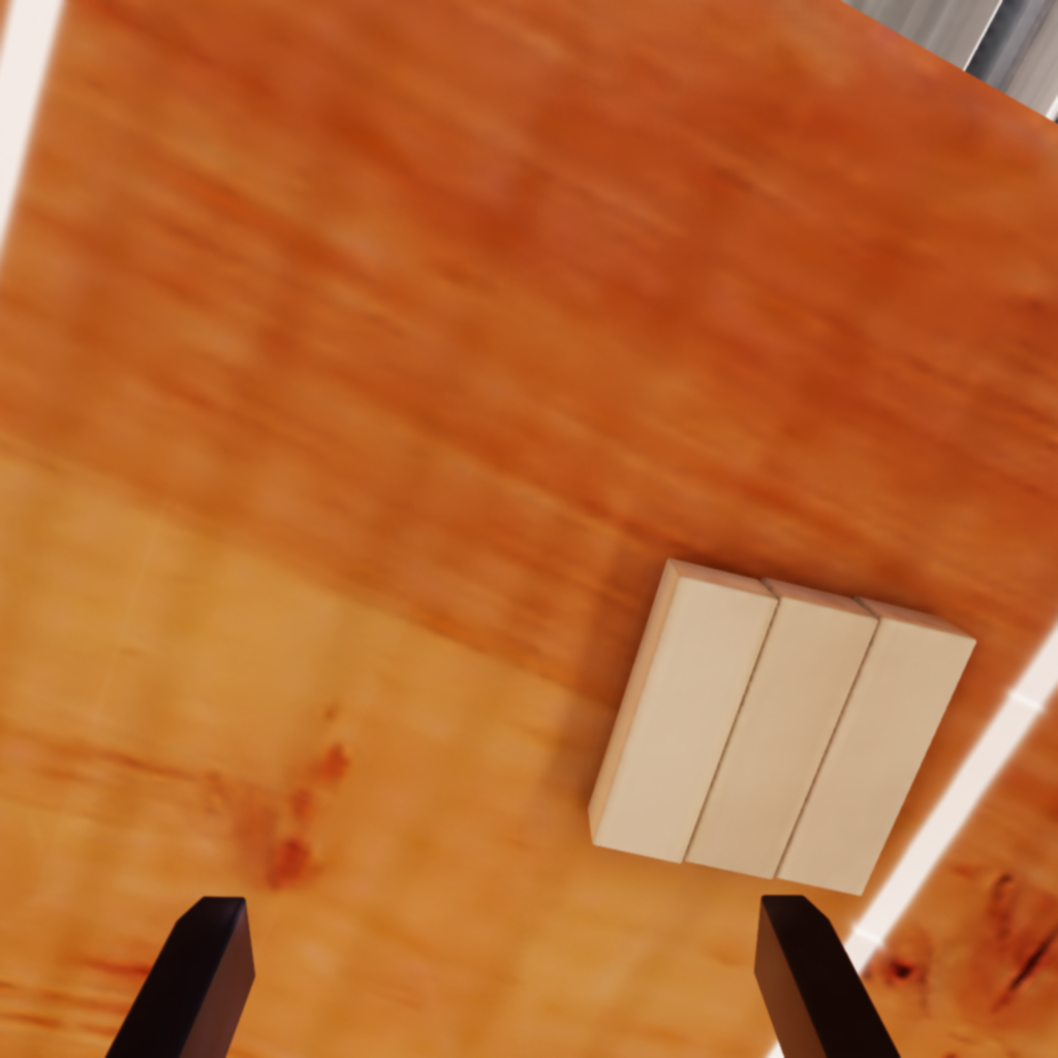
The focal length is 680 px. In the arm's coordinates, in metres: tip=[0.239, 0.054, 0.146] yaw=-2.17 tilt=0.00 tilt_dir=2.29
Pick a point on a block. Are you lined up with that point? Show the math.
Block: pixel (690, 686)
Going straight down, the gripper lands at: (512, 718)
Error right in the image ≈ 0.043 m
Error up in the image ≈ 0.017 m
Image right, in the arm's axes = (cos(yaw), sin(yaw)) = (cos(-2.17), sin(-2.17)) = (-0.564, -0.826)
Image up, in the arm's axes = (-sin(yaw), cos(yaw)) = (0.826, -0.564)
Move = error right × image right + error up × image up = 0.043 × (-0.564, -0.826) + 0.017 × (0.826, -0.564) = (-0.010, -0.045) m
New position = tip + move = (0.239, 0.054) + (-0.010, -0.045) = (0.229, 0.009) m
Length of the move = √((-0.010)² + (-0.045)²) = 0.046 m
Lined up (within 0.02 m)? 0.046 ≥ 0.02, so no
